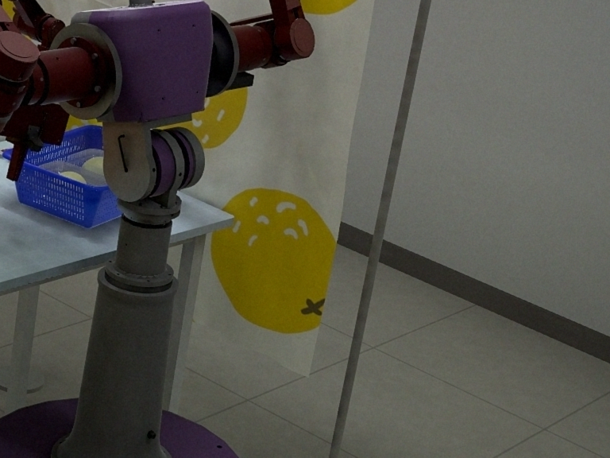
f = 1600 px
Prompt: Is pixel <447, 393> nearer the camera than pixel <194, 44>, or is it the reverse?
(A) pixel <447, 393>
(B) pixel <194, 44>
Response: B

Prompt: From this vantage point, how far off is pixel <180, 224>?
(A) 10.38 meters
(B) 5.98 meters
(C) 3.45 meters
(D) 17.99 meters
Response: C

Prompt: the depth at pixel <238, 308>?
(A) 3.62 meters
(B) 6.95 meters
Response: A

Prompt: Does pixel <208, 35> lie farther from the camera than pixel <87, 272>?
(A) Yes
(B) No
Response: B

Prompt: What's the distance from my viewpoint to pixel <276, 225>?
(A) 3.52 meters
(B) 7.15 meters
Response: A

